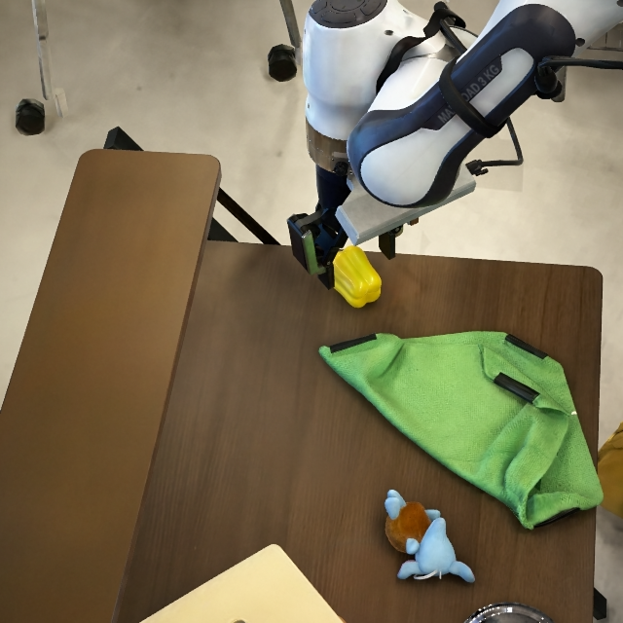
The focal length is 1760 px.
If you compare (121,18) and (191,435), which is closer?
(191,435)

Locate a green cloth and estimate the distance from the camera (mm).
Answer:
[516,425], 1702 mm

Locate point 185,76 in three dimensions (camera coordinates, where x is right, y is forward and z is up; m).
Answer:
(-0.226, 3.162, 0.422)

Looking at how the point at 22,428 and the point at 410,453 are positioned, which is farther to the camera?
the point at 410,453

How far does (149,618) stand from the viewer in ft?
4.808

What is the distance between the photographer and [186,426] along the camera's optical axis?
1.740 metres

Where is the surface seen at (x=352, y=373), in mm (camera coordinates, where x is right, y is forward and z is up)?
(41, 1753, -62)

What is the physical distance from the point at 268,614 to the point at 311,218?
1.418ft

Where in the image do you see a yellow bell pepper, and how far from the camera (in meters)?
(347, 263), 1.819 meters

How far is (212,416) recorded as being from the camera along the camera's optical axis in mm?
1748

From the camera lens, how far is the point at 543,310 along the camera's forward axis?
182.2cm

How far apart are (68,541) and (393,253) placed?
501 mm

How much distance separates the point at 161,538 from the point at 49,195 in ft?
4.638

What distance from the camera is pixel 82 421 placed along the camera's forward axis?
1.587 m

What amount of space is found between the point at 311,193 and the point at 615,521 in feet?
2.631

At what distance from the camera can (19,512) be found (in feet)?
5.003

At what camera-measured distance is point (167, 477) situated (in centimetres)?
170.0

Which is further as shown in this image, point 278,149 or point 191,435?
point 278,149

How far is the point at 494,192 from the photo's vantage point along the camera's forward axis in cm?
293.3
